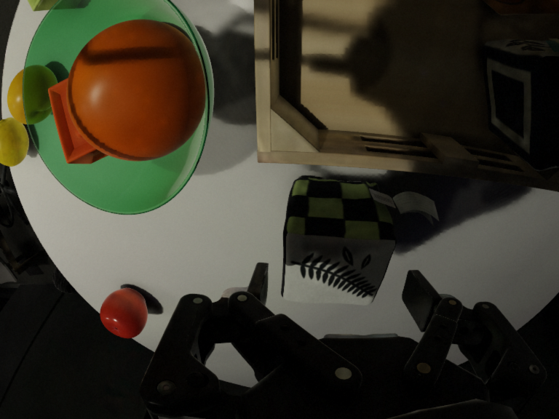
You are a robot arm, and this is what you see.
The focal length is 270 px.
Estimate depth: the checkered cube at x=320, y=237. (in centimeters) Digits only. 16.7
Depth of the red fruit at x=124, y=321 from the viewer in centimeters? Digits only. 31.3
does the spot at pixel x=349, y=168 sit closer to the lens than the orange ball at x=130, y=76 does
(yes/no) no
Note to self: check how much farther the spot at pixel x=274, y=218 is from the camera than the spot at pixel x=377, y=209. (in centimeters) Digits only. 7.6
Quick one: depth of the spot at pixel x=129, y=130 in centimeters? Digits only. 9.1
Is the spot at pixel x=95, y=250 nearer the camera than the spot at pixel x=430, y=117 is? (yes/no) no
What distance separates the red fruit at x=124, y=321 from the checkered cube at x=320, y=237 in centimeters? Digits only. 32.0
